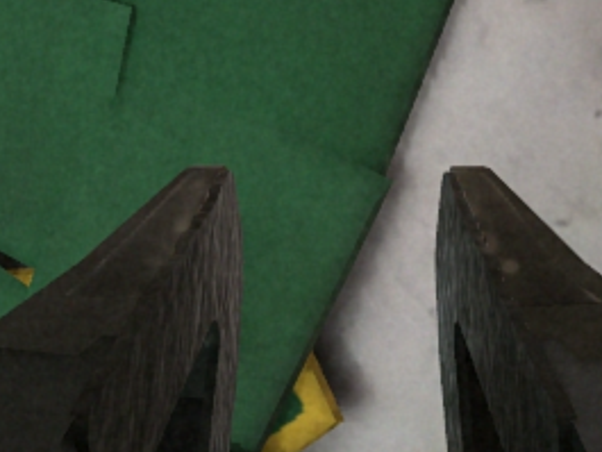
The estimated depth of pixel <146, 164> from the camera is 7.1 inches.
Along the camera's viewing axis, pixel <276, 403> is 6.9 inches out.
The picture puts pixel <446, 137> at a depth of 6.4 inches.
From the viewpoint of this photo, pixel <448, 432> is 3.3 inches away.
